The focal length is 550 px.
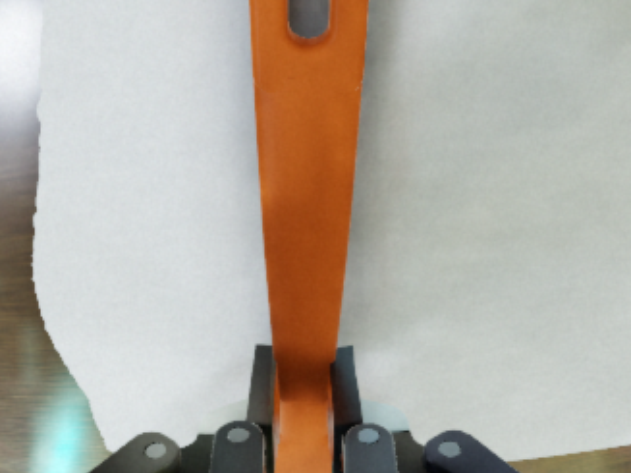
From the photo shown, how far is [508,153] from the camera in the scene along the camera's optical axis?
0.123 meters

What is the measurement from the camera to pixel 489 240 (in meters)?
0.144

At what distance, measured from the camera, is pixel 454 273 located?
0.153m

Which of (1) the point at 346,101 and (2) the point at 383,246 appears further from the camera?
(2) the point at 383,246

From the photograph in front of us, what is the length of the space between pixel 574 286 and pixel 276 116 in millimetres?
113

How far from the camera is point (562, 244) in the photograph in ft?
0.477

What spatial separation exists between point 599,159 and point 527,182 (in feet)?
0.066

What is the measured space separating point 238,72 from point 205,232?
0.154 ft

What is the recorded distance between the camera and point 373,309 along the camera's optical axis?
16.3cm

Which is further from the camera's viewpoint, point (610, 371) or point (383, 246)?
point (610, 371)

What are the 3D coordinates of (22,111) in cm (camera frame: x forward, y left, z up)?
(11.4, 6.9, 3.0)

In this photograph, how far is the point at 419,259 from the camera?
148mm

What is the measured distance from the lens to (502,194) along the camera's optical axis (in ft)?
0.434

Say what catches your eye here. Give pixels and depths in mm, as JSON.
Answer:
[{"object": "spatula", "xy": [307, 78], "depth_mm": 95}]

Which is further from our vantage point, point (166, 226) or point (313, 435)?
point (313, 435)

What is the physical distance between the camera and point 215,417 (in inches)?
5.30

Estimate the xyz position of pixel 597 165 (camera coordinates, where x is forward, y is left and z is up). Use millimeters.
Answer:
(126, -72, 19)

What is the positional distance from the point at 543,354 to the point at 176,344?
5.14 inches
